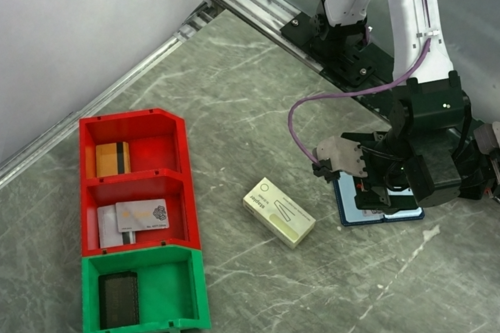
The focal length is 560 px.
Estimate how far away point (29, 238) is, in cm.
95.5
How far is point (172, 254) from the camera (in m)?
0.89
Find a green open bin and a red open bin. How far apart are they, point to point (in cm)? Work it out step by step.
Green open bin: at (161, 282), depth: about 90.7 cm
Red open bin: at (99, 194), depth: about 94.0 cm
Gap in the image plane: about 17.7 cm
Depth gap = 94.0 - 90.7 = 3.3 cm
Straight-line distance = sqrt(gap in the image plane^2 + depth gap^2) = sqrt(17.7^2 + 3.3^2) = 18.0 cm
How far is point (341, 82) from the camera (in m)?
1.09
